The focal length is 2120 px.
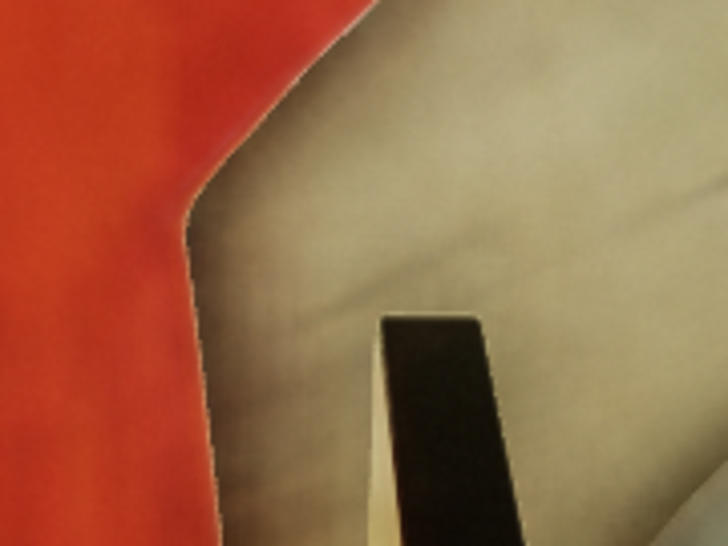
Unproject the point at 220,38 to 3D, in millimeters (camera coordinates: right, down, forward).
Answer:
(-9, -15, 131)

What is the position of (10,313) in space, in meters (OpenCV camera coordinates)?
(-0.023, 0.003, 0.138)

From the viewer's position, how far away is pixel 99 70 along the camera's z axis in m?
0.13

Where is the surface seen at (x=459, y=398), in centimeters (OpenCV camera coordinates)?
(0.6, 0.7, 12.7)

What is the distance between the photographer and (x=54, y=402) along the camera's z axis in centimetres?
14.2

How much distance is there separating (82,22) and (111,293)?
0.063 ft

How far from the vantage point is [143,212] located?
136 mm

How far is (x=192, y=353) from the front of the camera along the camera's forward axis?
0.476 feet

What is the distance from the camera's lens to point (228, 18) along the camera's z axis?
13.1cm

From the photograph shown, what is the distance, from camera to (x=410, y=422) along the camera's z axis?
0.410 feet

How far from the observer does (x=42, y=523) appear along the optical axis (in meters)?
0.15

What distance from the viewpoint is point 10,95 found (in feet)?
0.43

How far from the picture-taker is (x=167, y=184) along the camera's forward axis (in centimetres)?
13.6
